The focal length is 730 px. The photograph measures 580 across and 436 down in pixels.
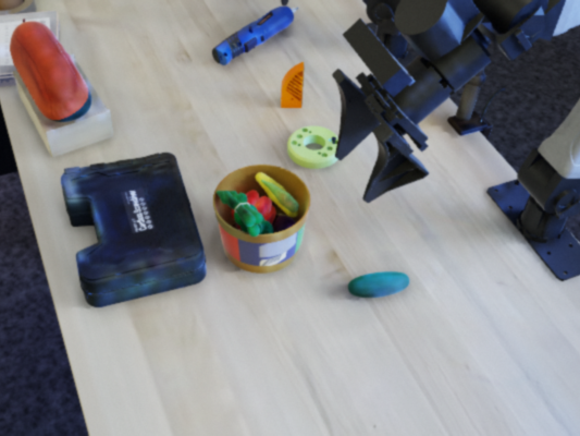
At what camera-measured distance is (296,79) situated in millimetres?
1271

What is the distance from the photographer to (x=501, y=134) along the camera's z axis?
258.1cm

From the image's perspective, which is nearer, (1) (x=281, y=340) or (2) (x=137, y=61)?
(1) (x=281, y=340)

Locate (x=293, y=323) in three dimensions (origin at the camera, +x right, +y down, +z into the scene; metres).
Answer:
(0.004, 0.145, 1.013)

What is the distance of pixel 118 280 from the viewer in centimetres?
98.5

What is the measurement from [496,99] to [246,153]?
1.722m

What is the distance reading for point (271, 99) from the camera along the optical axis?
52.54 inches

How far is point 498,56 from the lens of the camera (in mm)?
2891

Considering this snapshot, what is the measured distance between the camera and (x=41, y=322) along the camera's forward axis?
6.551 feet

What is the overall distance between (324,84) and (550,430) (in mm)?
729

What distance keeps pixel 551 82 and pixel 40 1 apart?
196.9 centimetres

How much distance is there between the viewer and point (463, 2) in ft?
2.369

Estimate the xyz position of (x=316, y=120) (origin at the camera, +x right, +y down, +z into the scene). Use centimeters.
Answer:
(4.6, -17.3, 130.0)

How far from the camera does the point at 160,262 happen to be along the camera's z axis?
0.995m

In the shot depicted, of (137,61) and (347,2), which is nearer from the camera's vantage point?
(137,61)

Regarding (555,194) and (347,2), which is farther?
(347,2)

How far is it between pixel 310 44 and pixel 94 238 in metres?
0.616
